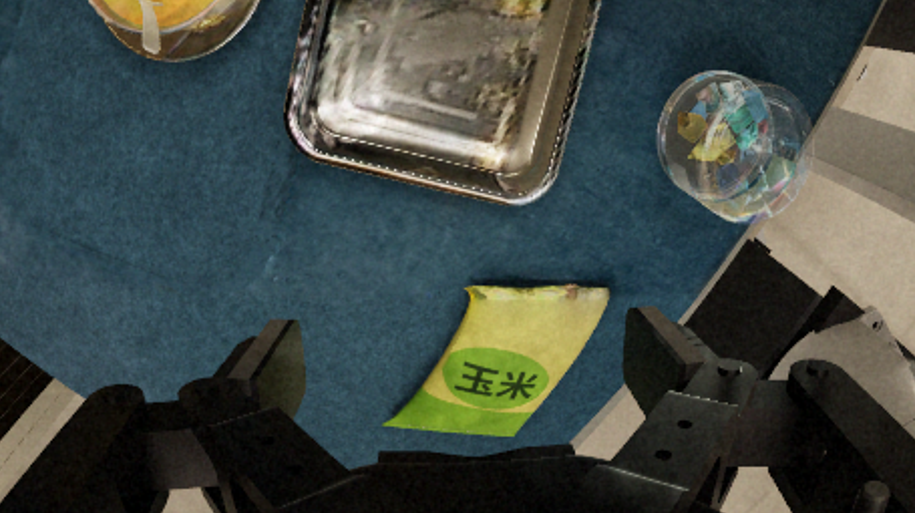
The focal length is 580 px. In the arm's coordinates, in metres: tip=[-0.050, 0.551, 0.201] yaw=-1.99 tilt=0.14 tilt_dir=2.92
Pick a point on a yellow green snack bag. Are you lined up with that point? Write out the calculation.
Yellow green snack bag: pixel (503, 377)
Going straight down, the gripper lands at: (439, 135)
Offset right in the picture ≈ 0.043 m
Offset up in the picture ≈ -0.185 m
Picture right, in the arm's axes = (cos(yaw), sin(yaw)) = (cos(-1.99), sin(-1.99)) = (-0.407, -0.913)
Picture up, in the arm's axes = (-sin(yaw), cos(yaw)) = (0.913, -0.407)
Move = offset right · picture right + offset up · picture up = 0.043 · (-0.407, -0.913) + (-0.185) · (0.913, -0.407) = (-0.186, 0.036) m
Target = tip + move = (-0.050, 0.551) + (-0.186, 0.036) = (-0.236, 0.587) m
Distance to move = √((-0.186)² + 0.036²) = 0.189 m
Lined up (within 0.02 m)? 0.189 ≥ 0.02, so no
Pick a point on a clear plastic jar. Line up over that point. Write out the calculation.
Clear plastic jar: pixel (763, 163)
Going straight down, the gripper lands at: (439, 135)
Offset right in the picture ≈ 0.218 m
Offset up in the picture ≈ -0.011 m
Picture right, in the arm's axes = (cos(yaw), sin(yaw)) = (cos(-1.99), sin(-1.99)) = (-0.407, -0.913)
Picture up, in the arm's axes = (-sin(yaw), cos(yaw)) = (0.913, -0.407)
Move = offset right · picture right + offset up · picture up = 0.218 · (-0.407, -0.913) + (-0.011) · (0.913, -0.407) = (-0.099, -0.195) m
Target = tip + move = (-0.050, 0.551) + (-0.099, -0.195) = (-0.149, 0.356) m
Distance to move = √((-0.099)² + (-0.195)²) = 0.219 m
Lined up already (within 0.02 m)? 0.219 ≥ 0.02, so no
